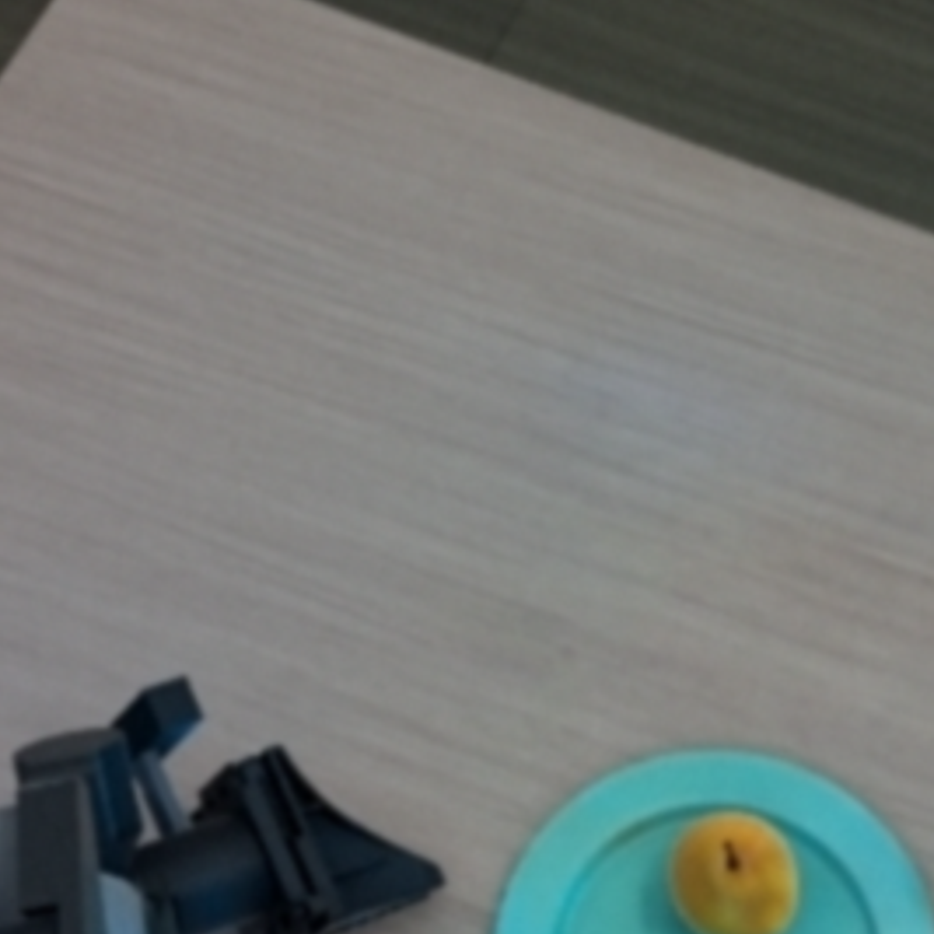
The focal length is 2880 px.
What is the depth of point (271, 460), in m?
1.711
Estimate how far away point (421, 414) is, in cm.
172.1
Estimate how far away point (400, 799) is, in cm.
161.4
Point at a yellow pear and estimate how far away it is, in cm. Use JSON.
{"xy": [708, 862], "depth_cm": 150.3}
